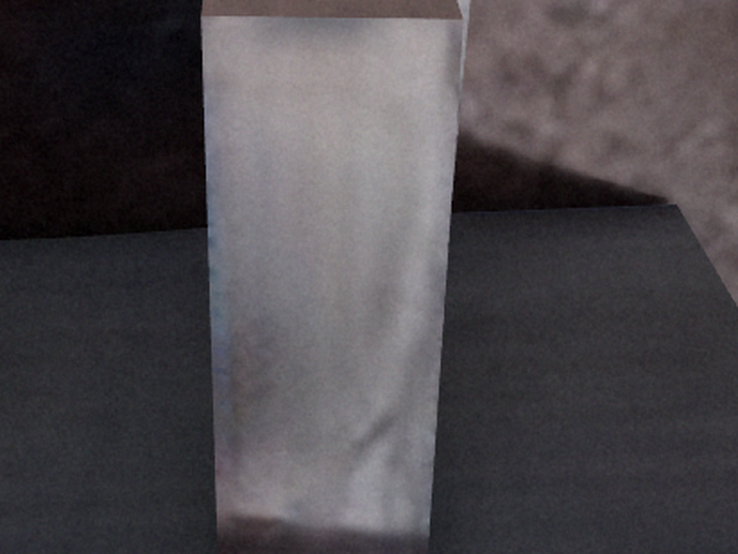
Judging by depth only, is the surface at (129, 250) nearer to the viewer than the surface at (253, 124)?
no
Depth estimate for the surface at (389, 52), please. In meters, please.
roughly 0.137 metres
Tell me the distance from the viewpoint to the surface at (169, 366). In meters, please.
roughly 0.218 metres
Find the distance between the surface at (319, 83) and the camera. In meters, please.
roughly 0.138 metres
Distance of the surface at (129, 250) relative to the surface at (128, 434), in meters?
roughly 0.053 metres
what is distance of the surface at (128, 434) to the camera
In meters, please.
roughly 0.204 metres
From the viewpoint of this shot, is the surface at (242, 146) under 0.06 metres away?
no
